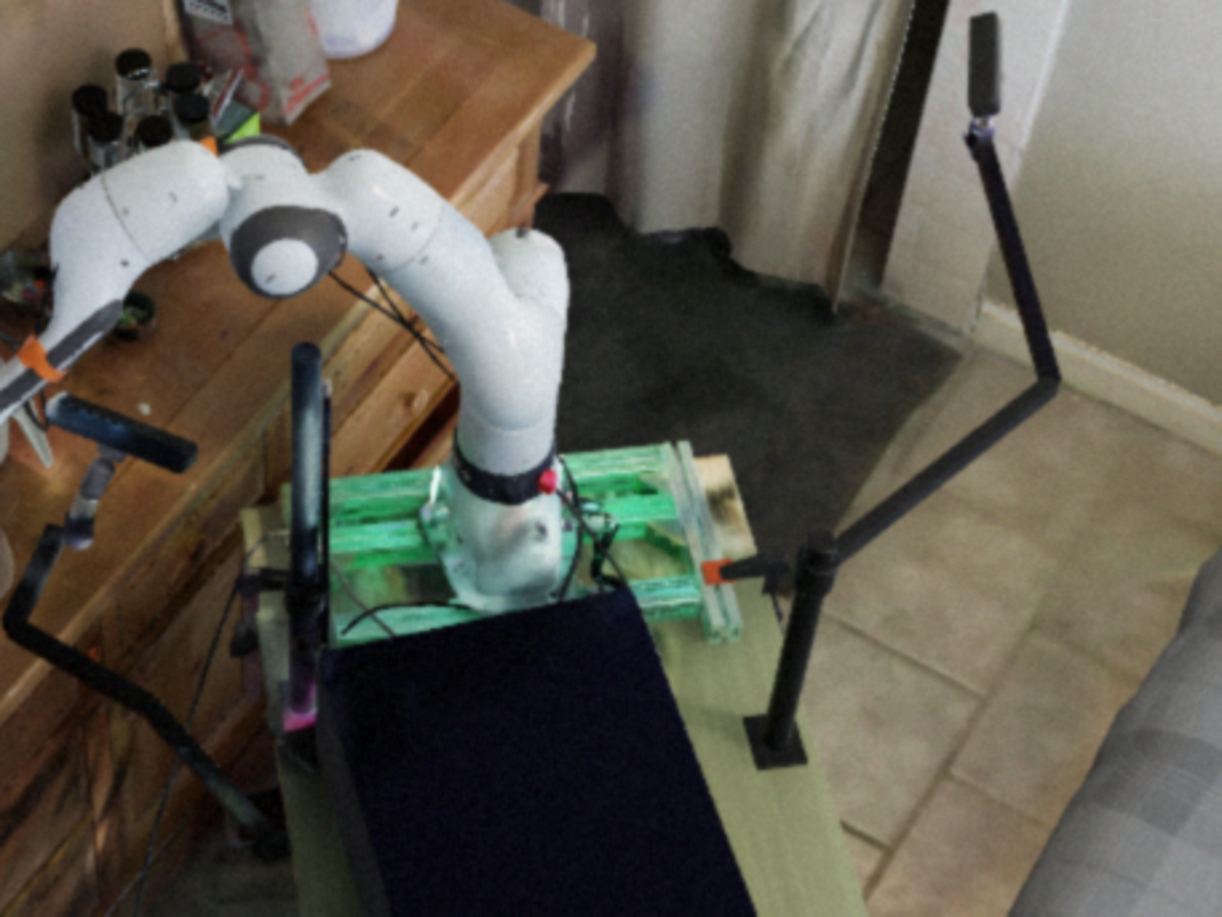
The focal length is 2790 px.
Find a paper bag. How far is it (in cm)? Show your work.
Pixel: (274, 33)
Opposite edges: (187, 45), (310, 6)
Apparent span = √((310 - 187)² + (45 - 6)²) = 129 px
Real span ≈ 17.1 cm
Depth = focal length × real span / apparent span = 2790 × 17.1 / 129 = 369.8 cm
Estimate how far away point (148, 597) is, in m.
3.419
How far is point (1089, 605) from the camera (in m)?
4.287
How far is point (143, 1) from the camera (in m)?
3.525
